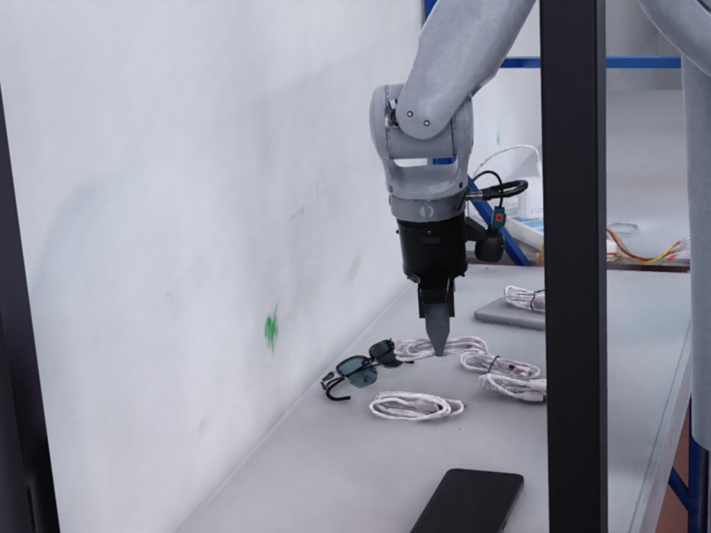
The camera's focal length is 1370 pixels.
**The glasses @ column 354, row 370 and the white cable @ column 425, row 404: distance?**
roughly 0.3 ft

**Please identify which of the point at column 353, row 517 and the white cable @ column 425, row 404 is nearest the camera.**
the point at column 353, row 517

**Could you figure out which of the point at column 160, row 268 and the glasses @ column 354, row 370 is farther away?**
the glasses @ column 354, row 370

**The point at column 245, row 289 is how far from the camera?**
roughly 4.4 ft

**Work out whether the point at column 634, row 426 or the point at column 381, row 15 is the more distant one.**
the point at column 381, row 15

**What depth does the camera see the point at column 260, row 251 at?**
roughly 4.5 ft

